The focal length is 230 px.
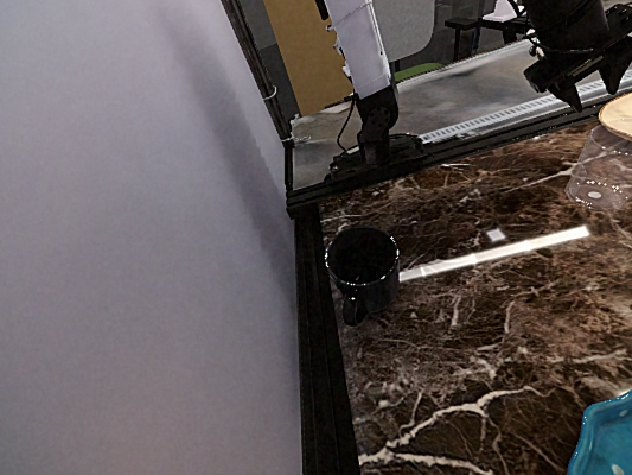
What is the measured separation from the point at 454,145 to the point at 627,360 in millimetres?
423

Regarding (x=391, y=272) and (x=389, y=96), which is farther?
(x=389, y=96)

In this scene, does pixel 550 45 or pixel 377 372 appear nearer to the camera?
pixel 377 372

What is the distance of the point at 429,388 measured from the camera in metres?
0.237

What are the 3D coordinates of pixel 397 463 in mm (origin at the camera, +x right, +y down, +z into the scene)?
(79, 212, 211)

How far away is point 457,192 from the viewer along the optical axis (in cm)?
39.5

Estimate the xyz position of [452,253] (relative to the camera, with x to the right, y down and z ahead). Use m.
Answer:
(0.205, 0.023, 0.326)

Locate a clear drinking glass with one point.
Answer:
(629, 169)

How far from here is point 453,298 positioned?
286 millimetres

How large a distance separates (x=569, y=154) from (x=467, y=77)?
44.1 cm

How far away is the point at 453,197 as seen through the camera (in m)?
0.391

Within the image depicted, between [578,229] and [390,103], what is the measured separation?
1.051 feet

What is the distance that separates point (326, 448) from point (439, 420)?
0.134 m

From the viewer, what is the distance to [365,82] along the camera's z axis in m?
0.354

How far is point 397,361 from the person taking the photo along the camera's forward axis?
263 mm

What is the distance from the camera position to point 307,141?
2.279ft

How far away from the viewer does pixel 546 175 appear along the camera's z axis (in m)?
0.361

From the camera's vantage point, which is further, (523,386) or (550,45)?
(550,45)
